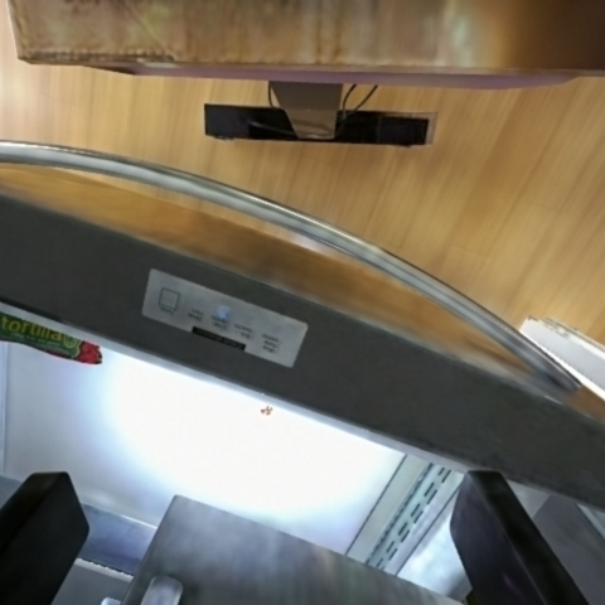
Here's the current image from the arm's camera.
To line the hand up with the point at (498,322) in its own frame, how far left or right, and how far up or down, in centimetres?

21.1 cm right / 7.7 cm down

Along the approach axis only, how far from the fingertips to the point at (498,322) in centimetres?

around 22.9 cm

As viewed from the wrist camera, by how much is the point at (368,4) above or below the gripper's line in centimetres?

20.7 cm up

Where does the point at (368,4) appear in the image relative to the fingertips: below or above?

above

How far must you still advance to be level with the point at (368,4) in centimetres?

around 32.9 cm

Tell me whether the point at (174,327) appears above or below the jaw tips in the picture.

above

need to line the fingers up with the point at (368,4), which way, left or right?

right

